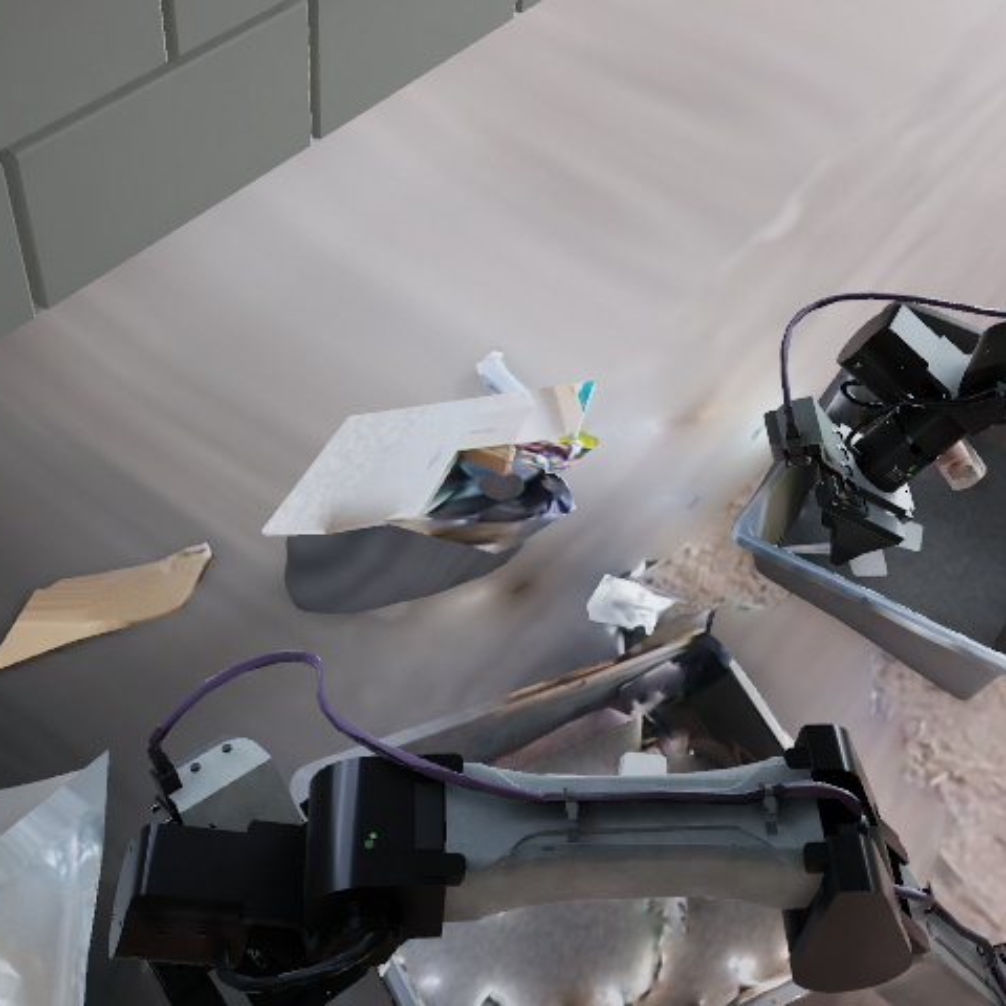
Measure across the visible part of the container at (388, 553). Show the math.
Physical size ≈ 25.4 cm
Edge pixels: (291, 599), (558, 475)
Size in pixels = √((558 − 291)² + (599 − 475)²) = 294 px
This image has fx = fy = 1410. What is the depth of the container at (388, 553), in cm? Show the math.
Distance = focal length × physical size ÷ size in pixels = 1410 × 25.4 ÷ 294 = 121.8 cm
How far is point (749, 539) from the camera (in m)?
1.274
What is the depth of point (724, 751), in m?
1.173
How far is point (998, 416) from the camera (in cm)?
113.9
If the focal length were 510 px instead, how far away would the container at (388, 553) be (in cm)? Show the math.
Distance = focal length × physical size ÷ size in pixels = 510 × 25.4 ÷ 294 = 44.1 cm
